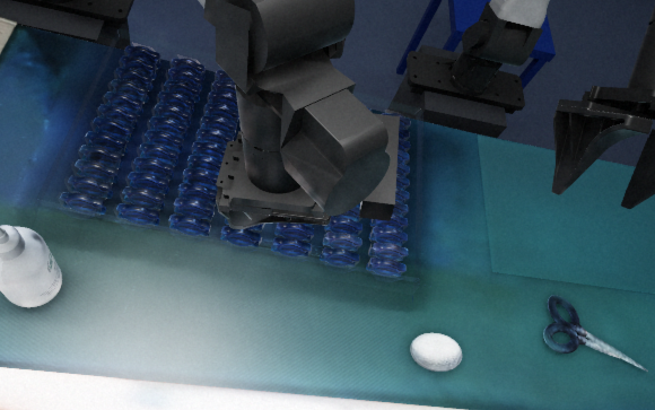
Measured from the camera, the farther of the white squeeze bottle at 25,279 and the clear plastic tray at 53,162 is the clear plastic tray.
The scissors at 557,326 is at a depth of 660 mm.
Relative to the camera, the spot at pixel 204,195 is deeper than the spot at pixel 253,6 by 322 mm.
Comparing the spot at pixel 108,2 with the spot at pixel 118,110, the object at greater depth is the spot at pixel 108,2.
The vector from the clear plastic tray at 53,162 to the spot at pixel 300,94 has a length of 391 mm.
